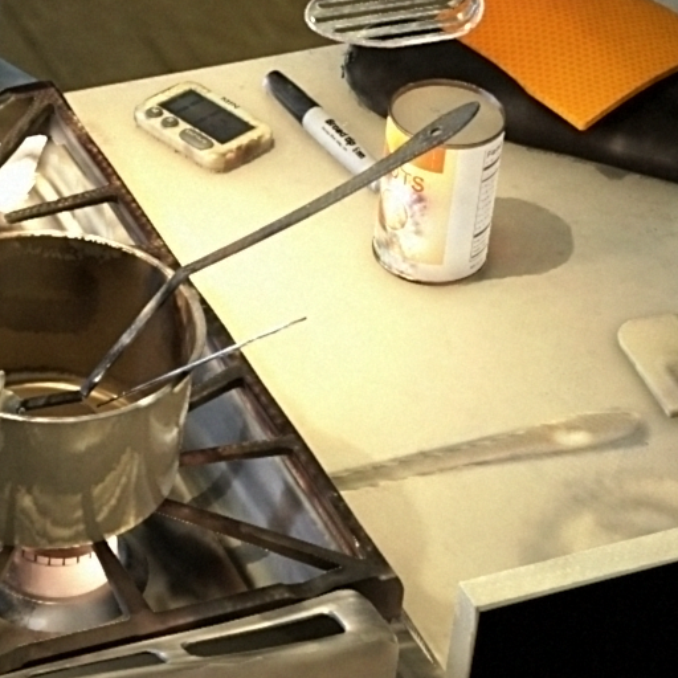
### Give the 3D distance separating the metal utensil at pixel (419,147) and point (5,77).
About 1.4 feet

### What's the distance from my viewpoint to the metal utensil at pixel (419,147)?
About 6.2 feet

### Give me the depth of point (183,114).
About 7.3 feet

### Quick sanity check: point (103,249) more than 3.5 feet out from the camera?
Yep

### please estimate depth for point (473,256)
About 7.0 feet

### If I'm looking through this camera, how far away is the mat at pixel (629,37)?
About 7.4 feet

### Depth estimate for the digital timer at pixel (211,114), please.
About 7.3 feet

